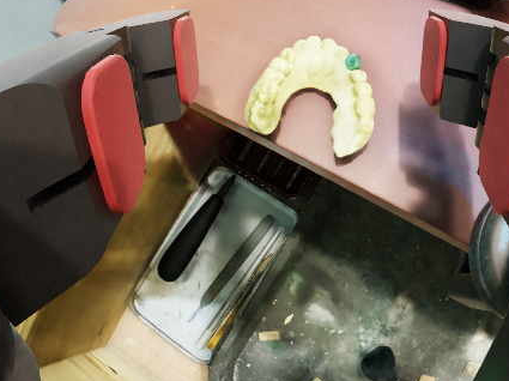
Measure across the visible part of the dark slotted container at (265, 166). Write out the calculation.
True size ≈ 9.8 cm
Opposite edges: (220, 143), (305, 187)
Size in the image = √((305 − 220)² + (187 − 143)²) = 96 px
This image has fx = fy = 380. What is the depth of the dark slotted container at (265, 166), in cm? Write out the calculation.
Depth = focal length × true size ÷ size in the image = 380 × 9.8 ÷ 96 = 38.8 cm
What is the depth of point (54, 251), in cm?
6.0
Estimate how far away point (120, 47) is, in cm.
8.2
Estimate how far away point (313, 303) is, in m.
0.35
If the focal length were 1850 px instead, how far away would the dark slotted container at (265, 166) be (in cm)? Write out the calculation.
Depth = focal length × true size ÷ size in the image = 1850 × 9.8 ÷ 96 = 188.9 cm
